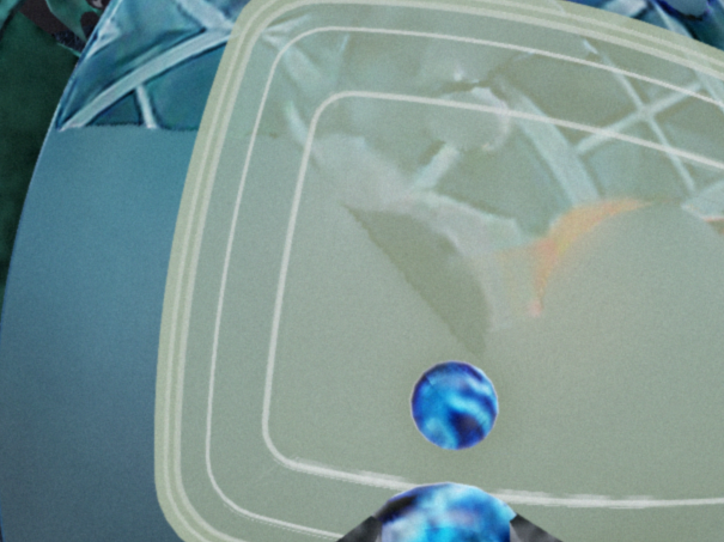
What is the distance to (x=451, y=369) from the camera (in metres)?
0.13

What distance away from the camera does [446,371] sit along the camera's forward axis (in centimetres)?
12.7

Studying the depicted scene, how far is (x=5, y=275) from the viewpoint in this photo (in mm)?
641

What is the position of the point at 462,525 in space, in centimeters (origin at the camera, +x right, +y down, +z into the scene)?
(1.4, 3.7, 5.6)

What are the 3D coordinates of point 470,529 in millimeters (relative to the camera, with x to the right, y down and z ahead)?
(15, 38, 55)

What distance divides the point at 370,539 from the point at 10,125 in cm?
88.1

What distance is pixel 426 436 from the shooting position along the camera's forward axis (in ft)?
0.41

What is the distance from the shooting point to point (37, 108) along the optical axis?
63.9cm

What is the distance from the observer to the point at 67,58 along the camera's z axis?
67.0 cm

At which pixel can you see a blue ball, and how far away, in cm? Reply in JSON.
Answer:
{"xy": [445, 539], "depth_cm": 5.5}

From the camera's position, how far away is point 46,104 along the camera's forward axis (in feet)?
2.15

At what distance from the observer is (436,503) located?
5.9cm
